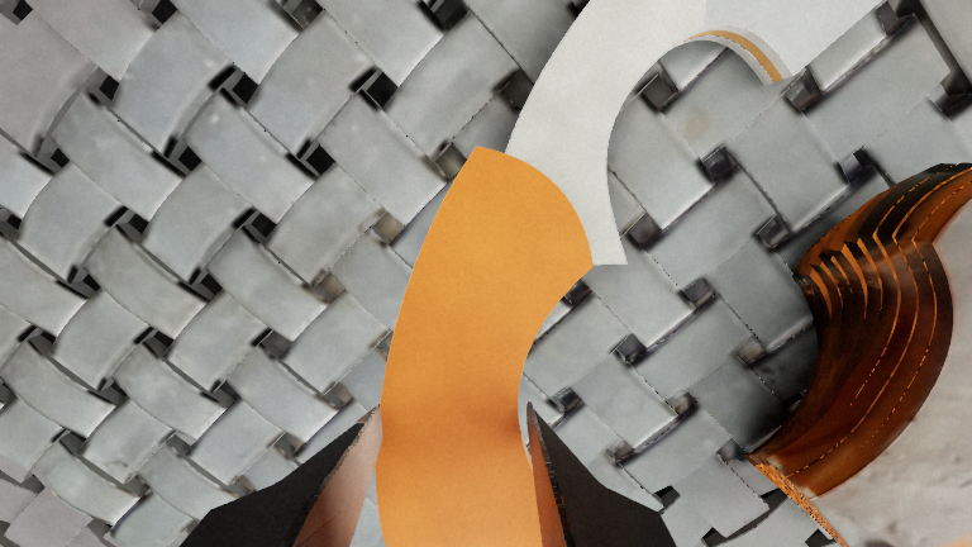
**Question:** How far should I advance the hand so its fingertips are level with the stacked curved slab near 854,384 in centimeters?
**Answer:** 3.6 cm

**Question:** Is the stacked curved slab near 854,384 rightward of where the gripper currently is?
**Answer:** yes

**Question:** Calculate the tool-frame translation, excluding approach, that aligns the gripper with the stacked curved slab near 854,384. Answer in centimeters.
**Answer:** 12.3 cm right / 1.5 cm down

